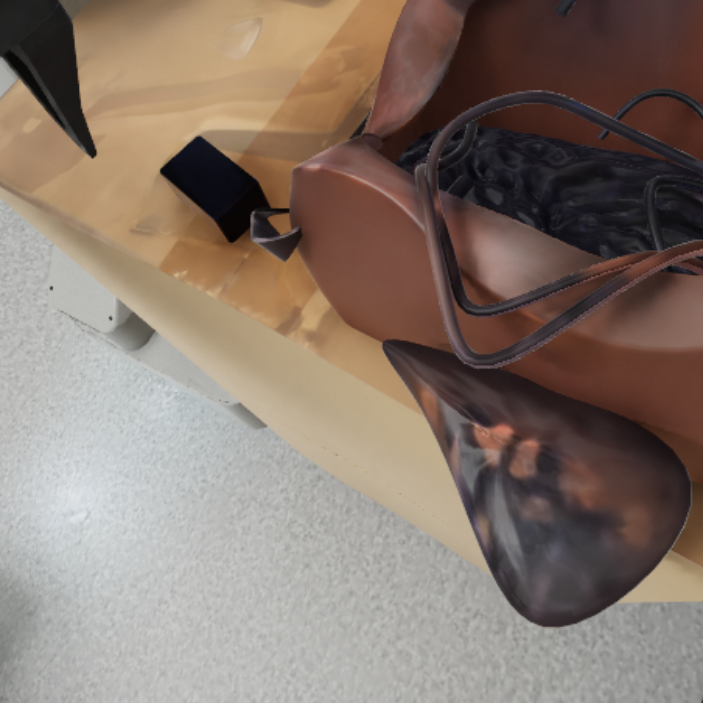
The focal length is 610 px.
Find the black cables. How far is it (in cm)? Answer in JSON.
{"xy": [601, 190], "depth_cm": 27.0}
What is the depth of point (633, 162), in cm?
28.3
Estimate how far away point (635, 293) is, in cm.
18.5
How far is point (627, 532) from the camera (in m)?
0.198
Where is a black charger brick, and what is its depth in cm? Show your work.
Position in the image: (207, 192)
Endpoints: (194, 211), (236, 163)
Size in pixels = sqrt((236 - 194)**2 + (211 - 163)**2) = 64 px
Real size ~ 3.8 cm
Depth = focal length * real size / size in pixels = 610 * 3.8 / 64 = 36.2 cm
